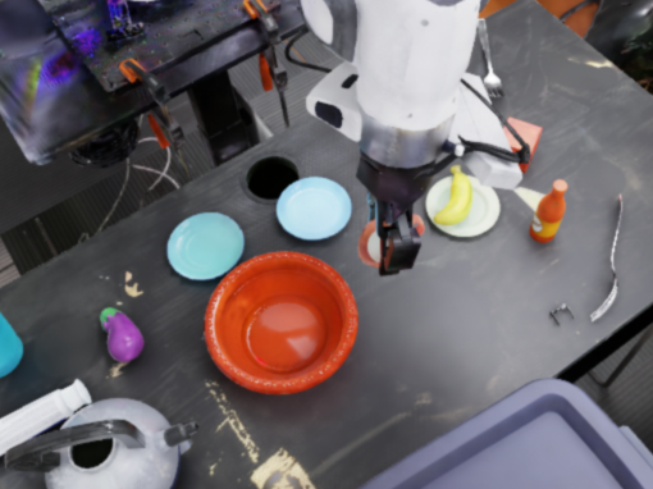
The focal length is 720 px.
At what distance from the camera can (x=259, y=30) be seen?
44.24 inches

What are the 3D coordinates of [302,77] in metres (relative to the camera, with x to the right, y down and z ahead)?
(-0.069, -0.486, 2.089)

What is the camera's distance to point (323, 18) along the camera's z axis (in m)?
0.58

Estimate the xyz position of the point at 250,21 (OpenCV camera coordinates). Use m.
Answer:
(-0.118, -0.348, 1.121)

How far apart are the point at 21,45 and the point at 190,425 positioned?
717 millimetres

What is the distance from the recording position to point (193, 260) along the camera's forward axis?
93.2 centimetres

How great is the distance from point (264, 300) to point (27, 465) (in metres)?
0.32

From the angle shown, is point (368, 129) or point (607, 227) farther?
point (607, 227)

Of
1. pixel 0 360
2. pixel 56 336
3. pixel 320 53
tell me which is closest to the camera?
pixel 0 360

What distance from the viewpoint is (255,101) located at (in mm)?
2053

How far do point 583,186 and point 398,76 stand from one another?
20.05 inches

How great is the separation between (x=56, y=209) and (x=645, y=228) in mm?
1497

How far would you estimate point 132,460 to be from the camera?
734mm

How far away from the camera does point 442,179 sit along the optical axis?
0.96 metres

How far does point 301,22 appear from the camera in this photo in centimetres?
112.7

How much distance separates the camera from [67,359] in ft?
2.88

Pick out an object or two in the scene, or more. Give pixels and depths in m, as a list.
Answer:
- turquoise plate [220, 236]: 0.947 m
- yellow banana [459, 213]: 0.913 m
- red bowl [309, 327]: 0.878 m
- white toothpaste tube [46, 411]: 0.814 m
- bar clamp [254, 4]: 1.108 m
- kettle [108, 451]: 0.814 m

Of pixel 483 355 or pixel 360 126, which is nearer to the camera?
pixel 360 126
